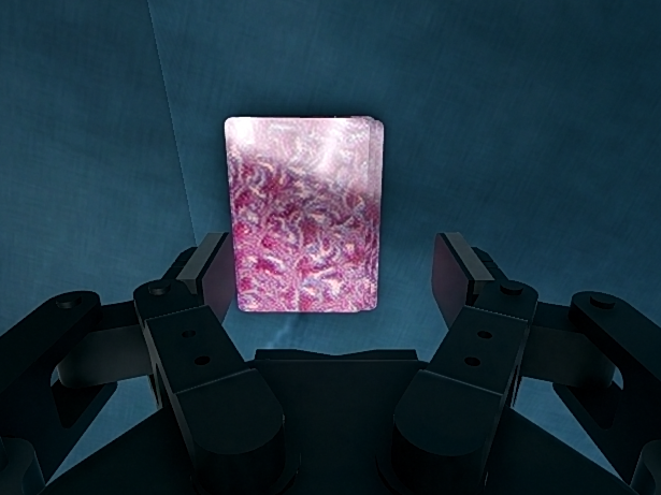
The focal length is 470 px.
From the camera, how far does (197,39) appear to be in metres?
0.178

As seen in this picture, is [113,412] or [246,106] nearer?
[246,106]

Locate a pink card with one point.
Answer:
(371, 184)

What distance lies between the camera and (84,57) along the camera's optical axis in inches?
7.05

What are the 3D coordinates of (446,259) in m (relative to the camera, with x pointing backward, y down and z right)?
(-0.139, 0.003, 0.034)

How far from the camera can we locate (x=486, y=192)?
201 mm

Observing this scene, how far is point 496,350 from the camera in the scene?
0.080 meters

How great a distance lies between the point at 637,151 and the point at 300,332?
0.165m

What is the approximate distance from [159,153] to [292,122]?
0.188 ft

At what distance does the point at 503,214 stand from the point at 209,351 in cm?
16.1

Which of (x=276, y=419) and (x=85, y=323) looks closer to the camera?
(x=276, y=419)

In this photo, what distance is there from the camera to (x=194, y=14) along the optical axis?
17.4cm

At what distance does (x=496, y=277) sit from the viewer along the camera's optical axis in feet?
0.420

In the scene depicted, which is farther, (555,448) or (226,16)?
(226,16)

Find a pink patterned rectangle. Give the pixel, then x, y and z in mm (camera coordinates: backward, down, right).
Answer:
[310, 258], at (-205, 5, -9)

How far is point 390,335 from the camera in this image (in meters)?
0.228

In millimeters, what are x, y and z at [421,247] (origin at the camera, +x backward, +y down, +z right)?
(-211, 0, 41)

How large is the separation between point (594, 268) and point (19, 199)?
255 mm

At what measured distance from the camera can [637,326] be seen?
9.6 centimetres
